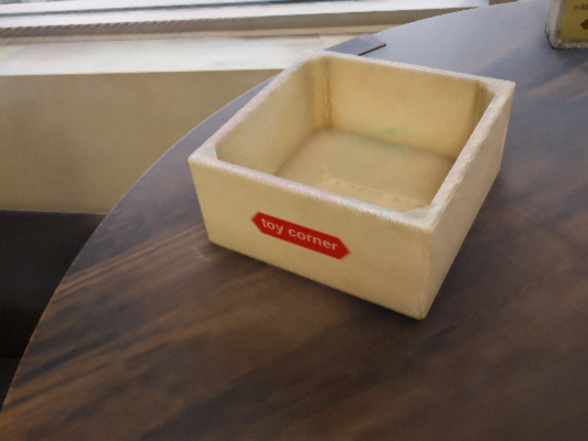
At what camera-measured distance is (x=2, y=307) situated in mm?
941

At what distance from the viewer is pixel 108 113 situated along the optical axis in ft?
3.396

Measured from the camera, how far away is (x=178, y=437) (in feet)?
0.814

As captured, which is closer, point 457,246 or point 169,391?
point 169,391

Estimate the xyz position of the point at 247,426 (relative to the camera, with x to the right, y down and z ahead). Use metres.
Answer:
(-0.020, 0.090, 0.249)

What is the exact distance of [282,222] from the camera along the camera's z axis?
28.7 cm

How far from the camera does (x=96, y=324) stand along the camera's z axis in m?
0.298

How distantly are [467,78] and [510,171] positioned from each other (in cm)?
7.0

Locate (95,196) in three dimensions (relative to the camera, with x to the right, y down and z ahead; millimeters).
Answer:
(-416, -50, 1190)

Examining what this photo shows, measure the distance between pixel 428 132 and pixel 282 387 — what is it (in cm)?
18.7

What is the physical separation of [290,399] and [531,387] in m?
0.105

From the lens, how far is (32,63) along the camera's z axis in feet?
3.388

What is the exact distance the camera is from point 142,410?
0.259 metres

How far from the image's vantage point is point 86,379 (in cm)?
27.4

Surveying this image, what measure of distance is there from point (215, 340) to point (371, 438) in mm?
89

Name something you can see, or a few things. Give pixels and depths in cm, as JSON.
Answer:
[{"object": "cream wooden box", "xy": [338, 187], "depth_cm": 35.2}]

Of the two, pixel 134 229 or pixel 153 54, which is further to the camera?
pixel 153 54

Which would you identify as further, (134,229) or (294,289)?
(134,229)
